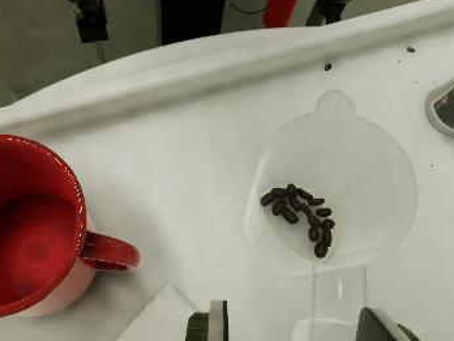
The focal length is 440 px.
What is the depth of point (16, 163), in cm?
24.0
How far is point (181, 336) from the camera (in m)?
0.273
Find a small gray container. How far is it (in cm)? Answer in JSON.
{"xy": [453, 111], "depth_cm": 30.4}
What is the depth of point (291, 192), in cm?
29.5
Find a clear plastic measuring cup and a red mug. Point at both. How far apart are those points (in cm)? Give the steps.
Clear plastic measuring cup: pixel (377, 190), depth ≈ 24.8 cm
Red mug: pixel (30, 260), depth ≈ 27.9 cm
Offset across the image ≈ 21.4 cm
Depth offset = 27.9 - 24.8 = 3.1 cm
Total distance = √(offset across the image² + depth offset²) = √(21.4² + 3.1²) = 21.6 cm
